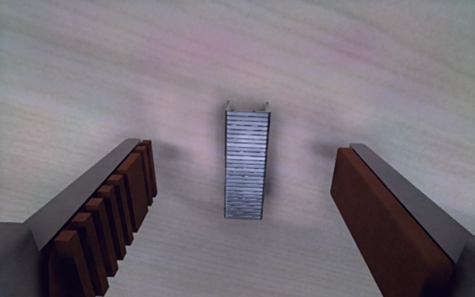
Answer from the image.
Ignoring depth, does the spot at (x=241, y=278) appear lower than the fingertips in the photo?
yes

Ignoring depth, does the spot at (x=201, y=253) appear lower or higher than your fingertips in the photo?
lower

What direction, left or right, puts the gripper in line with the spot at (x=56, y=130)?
left

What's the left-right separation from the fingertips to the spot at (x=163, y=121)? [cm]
2.4 centimeters to the left

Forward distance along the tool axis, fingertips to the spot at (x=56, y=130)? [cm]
1.3 centimeters

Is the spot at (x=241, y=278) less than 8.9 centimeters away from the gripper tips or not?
yes

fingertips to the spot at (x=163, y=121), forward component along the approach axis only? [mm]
13 millimeters

